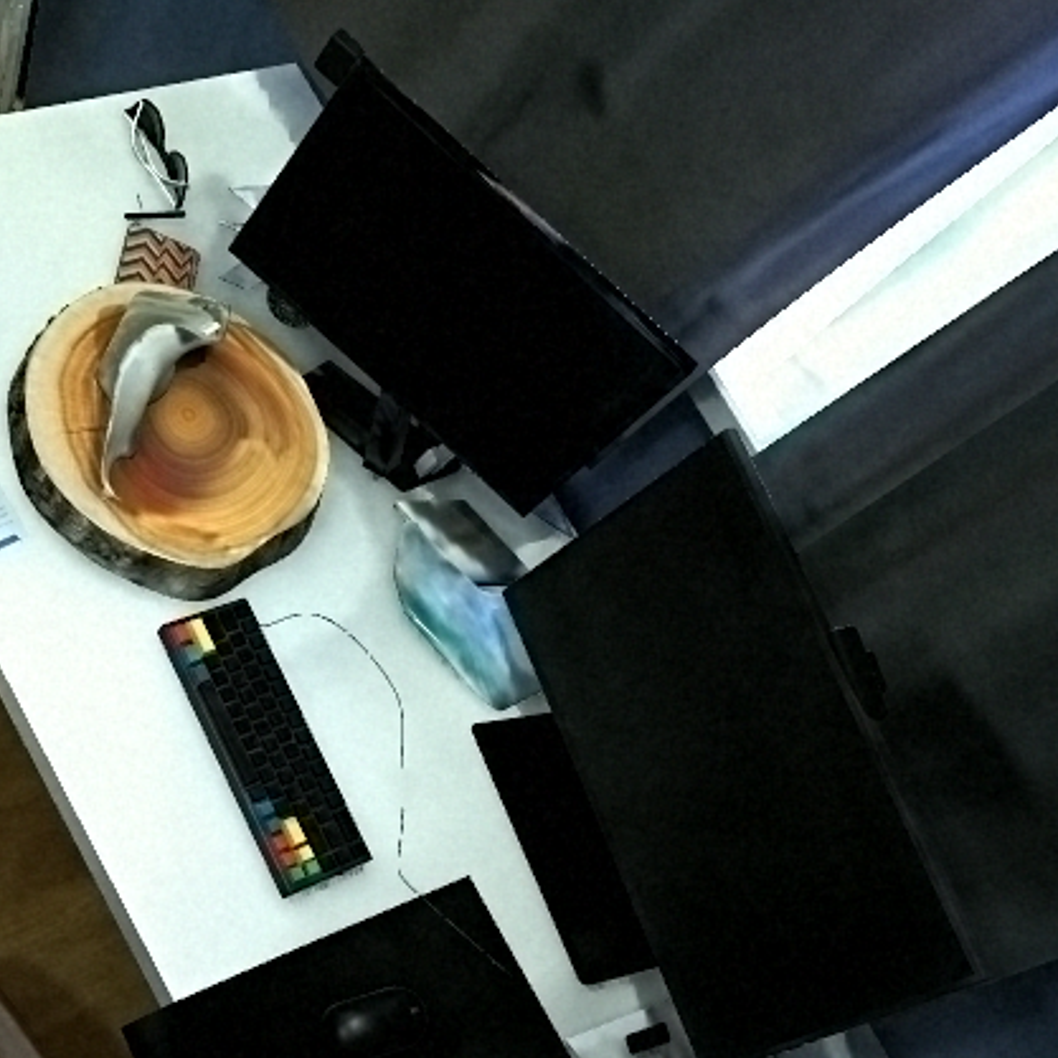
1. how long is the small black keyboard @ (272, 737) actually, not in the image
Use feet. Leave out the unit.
1
